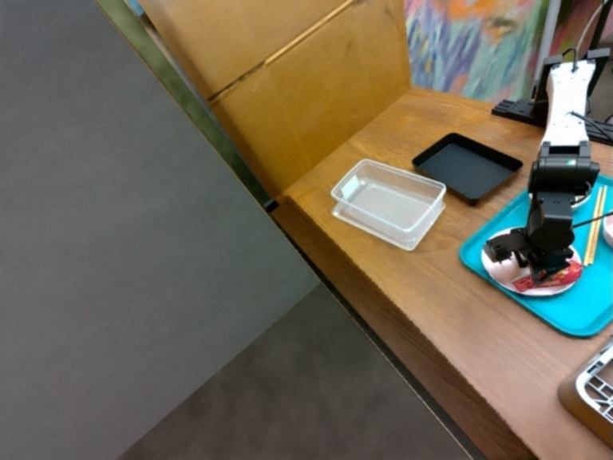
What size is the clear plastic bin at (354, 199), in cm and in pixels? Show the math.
Physical size ≈ 32.3 cm
Edge pixels: (347, 174), (434, 219)
Size in the image = sqrt((434 - 347)^2 + (219 - 174)^2) = 98 px
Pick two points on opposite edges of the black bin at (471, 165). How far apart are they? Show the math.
Physical size ≈ 27.3 cm
Edge pixels: (433, 144), (502, 187)
Size in the image = sqrt((502 - 433)^2 + (187 - 144)^2) = 81 px
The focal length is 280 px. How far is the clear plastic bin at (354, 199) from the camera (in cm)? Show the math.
Distance from the camera = focal length * physical size / size in the image = 280 * 32.3 / 98 = 92.3 cm
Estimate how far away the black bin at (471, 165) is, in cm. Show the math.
Distance from the camera = focal length * physical size / size in the image = 280 * 27.3 / 81 = 94.4 cm
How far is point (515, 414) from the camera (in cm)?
54.1
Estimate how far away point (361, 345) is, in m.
1.452
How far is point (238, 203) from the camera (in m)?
1.151
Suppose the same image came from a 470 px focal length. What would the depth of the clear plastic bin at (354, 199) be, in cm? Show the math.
Distance from the camera = focal length * physical size / size in the image = 470 * 32.3 / 98 = 154.9 cm
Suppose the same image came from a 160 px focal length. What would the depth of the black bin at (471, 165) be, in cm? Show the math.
Distance from the camera = focal length * physical size / size in the image = 160 * 27.3 / 81 = 53.9 cm
